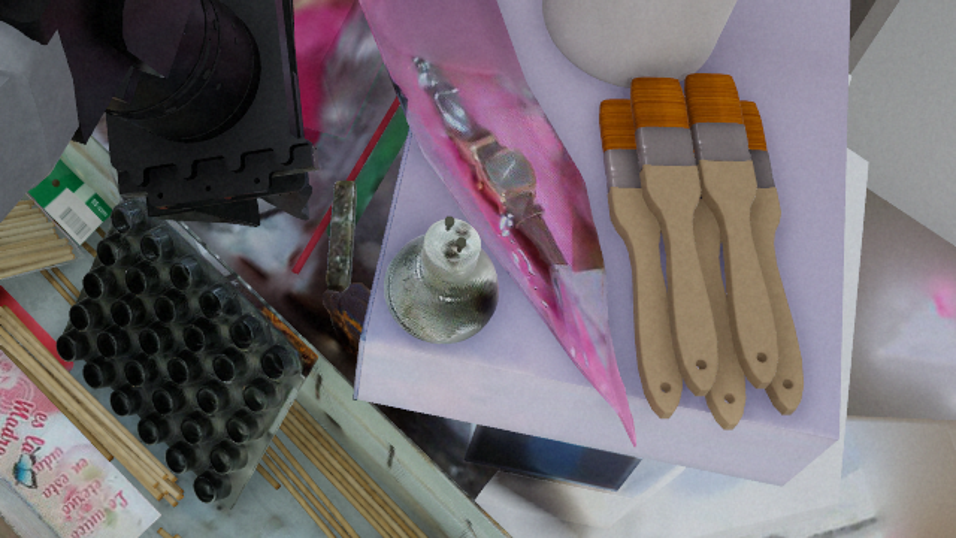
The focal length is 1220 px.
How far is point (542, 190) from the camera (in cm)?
52.1
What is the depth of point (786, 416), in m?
0.501
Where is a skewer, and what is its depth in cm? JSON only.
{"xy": [395, 505], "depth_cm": 62.8}
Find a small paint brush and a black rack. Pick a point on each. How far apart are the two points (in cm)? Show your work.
Small paint brush: pixel (659, 100), depth ≈ 54.3 cm
Black rack: pixel (242, 371), depth ≈ 59.0 cm
Gap across the image ≈ 23.2 cm
Depth gap = 59.0 - 54.3 = 4.7 cm
Total distance = √(gap across the image² + depth gap²) = √(23.2² + 4.7²) = 23.7 cm
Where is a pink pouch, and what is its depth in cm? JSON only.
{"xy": [478, 84], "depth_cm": 54.1}
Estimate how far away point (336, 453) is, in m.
0.638
